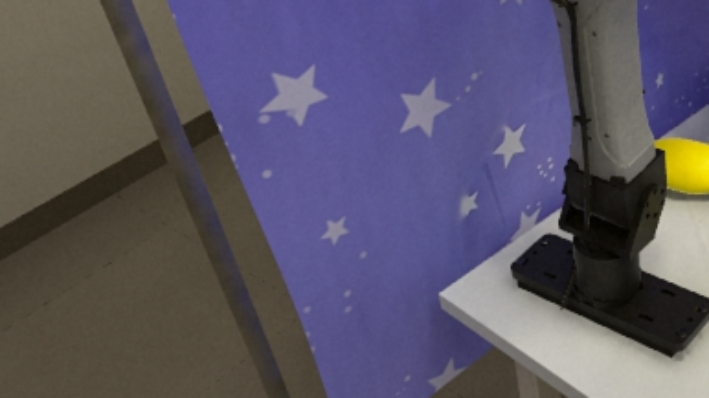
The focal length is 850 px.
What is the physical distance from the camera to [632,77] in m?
0.667

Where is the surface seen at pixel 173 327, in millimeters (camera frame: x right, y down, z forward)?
(-417, 304, 2095)

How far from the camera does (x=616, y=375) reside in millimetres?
741

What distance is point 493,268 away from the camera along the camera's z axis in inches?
35.23

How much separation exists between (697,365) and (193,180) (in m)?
0.477

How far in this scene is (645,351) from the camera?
755 millimetres

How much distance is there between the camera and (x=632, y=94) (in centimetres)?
67.5

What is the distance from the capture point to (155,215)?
98.66 inches

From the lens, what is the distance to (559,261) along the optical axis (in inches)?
33.31

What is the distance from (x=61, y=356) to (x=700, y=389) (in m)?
1.708

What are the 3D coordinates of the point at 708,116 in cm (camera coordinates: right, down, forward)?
(44.9, -10.6, 103.6)

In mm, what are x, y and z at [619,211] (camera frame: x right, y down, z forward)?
(231, 11, 720)

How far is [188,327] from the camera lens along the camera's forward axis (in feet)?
6.835

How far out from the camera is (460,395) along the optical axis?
171.9 cm
